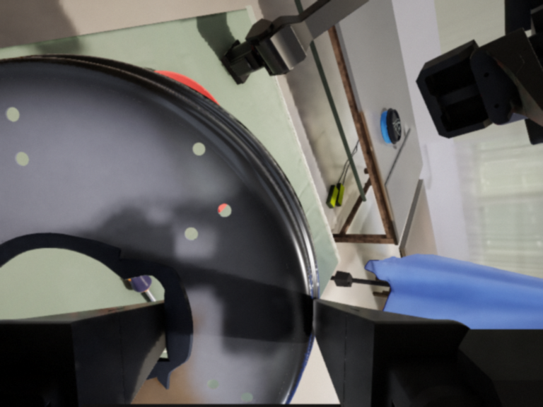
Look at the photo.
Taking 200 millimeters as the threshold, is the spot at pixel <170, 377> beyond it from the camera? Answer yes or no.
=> no
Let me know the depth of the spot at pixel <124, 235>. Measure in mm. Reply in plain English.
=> The depth of the spot at pixel <124, 235> is 123 millimeters.
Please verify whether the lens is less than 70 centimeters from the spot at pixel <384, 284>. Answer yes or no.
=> no
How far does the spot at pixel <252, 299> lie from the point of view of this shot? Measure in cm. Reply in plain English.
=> The distance from the camera to the spot at pixel <252, 299> is 12.9 centimeters.
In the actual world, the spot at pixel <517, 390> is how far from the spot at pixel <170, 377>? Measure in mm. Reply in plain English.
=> The 3D distance between the spot at pixel <517, 390> and the spot at pixel <170, 377> comes to 132 millimeters.
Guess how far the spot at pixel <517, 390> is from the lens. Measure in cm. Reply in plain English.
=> The depth of the spot at pixel <517, 390> is 5.6 centimeters.
